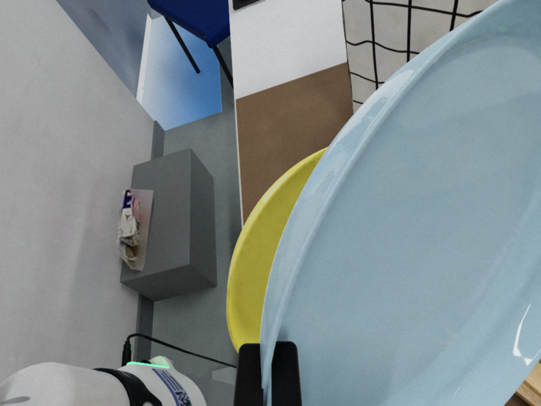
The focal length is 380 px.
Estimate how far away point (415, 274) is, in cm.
13.4
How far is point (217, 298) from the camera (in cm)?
131.0
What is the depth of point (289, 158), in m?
0.54
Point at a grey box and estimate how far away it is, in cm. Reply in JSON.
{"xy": [170, 233], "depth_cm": 125.0}
